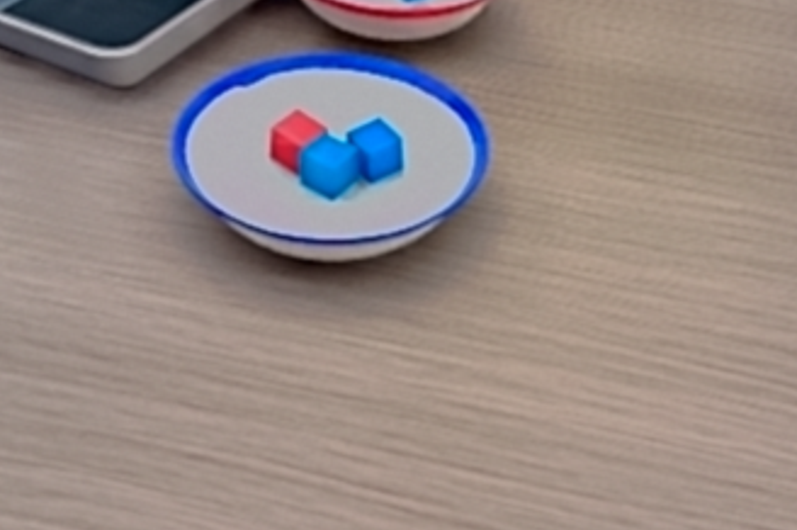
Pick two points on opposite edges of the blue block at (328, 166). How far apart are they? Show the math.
Real size ≈ 3.1 cm
Edge pixels: (299, 152), (356, 180)
Size in the image = √((356 - 299)² + (180 - 152)²) = 64 px
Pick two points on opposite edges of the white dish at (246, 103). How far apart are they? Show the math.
Real size ≈ 13.8 cm
Edge pixels: (172, 156), (487, 156)
Size in the image = 487 - 172 = 315 px
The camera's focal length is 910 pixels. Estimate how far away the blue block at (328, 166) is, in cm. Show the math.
Depth = focal length · real size / size in the image = 910 · 3.1 / 64 = 44.1 cm
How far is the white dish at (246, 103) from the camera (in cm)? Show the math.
Depth = focal length · real size / size in the image = 910 · 13.8 / 315 = 39.9 cm
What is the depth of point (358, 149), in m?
0.42
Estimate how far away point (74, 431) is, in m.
0.33
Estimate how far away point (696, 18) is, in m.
0.59
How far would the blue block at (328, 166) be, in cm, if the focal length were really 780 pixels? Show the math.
Depth = focal length · real size / size in the image = 780 · 3.1 / 64 = 37.8 cm
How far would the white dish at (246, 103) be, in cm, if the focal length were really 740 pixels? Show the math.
Depth = focal length · real size / size in the image = 740 · 13.8 / 315 = 32.4 cm
